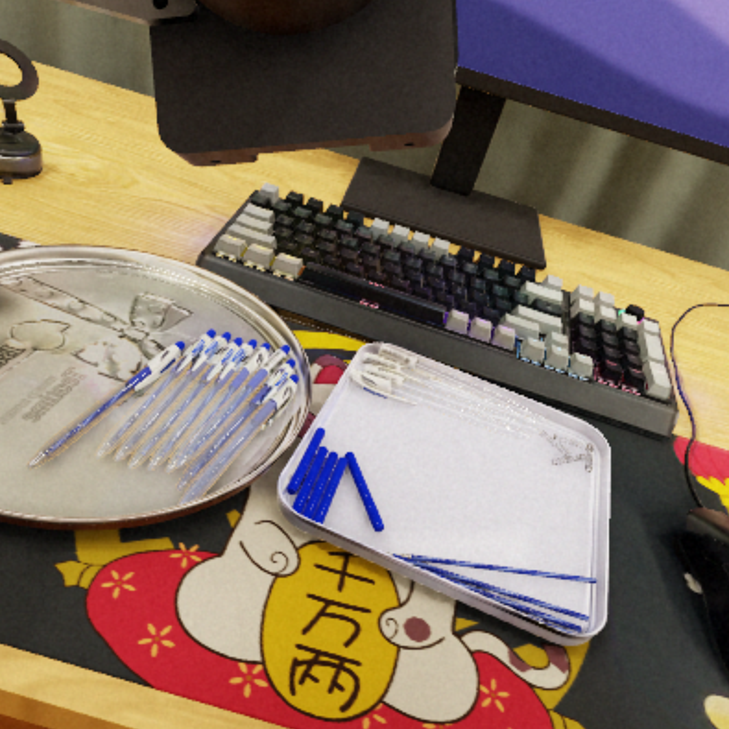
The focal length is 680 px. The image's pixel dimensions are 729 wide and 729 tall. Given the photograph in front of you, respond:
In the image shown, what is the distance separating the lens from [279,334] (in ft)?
1.58

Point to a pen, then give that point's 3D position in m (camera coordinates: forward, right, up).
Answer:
(203, 362), at (0.430, -0.102, 0.001)

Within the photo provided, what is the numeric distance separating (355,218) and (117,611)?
399 millimetres

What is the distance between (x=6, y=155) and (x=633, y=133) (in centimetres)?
58.6

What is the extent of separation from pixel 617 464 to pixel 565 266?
313 mm

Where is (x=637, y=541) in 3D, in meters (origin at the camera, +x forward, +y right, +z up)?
(0.419, 0.166, -0.108)

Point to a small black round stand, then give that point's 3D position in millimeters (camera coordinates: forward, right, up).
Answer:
(0, 159), at (566, -305, 172)

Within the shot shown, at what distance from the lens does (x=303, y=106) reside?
0.15 metres

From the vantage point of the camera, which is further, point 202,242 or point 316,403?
point 202,242

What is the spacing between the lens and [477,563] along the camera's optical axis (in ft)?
1.19

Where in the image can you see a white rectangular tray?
(489, 475)

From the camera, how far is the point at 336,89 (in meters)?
0.15

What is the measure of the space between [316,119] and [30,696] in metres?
0.25

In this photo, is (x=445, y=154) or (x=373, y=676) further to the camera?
(x=445, y=154)

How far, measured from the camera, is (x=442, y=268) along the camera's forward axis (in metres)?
0.57

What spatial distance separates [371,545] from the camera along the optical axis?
359mm

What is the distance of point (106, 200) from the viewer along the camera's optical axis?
1.952 ft

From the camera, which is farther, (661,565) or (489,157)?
(489,157)

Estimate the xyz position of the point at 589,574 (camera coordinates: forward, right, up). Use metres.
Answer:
(0.383, 0.126, -0.118)

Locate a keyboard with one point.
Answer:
[624, 353]

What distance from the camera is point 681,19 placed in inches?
25.09
